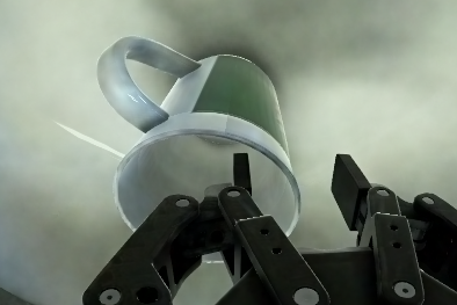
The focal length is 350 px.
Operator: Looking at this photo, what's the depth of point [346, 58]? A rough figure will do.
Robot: 22 cm
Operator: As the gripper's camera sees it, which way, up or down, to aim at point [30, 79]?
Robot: Up
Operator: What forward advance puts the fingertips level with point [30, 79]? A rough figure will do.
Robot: 8 cm
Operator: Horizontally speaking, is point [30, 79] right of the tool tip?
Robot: No
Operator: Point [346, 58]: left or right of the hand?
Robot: Right
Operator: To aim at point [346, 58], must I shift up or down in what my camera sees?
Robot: Up
